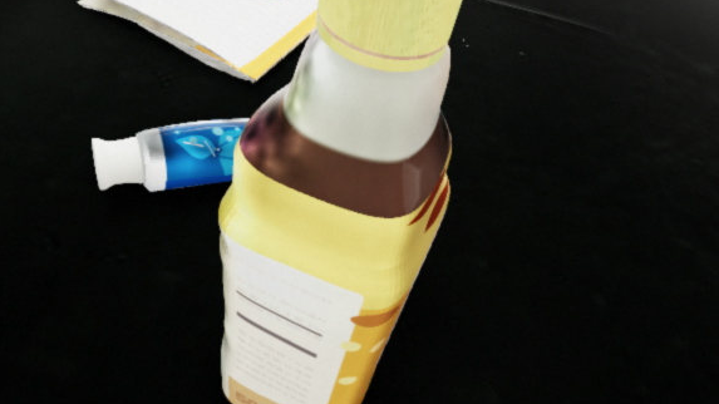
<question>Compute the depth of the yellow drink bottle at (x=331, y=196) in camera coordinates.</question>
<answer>131 millimetres.</answer>
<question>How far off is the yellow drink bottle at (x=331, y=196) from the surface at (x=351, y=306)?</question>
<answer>35 millimetres.</answer>
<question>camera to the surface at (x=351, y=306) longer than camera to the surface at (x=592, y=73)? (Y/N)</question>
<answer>N.</answer>
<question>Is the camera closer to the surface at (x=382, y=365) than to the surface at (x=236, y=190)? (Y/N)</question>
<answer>N.</answer>
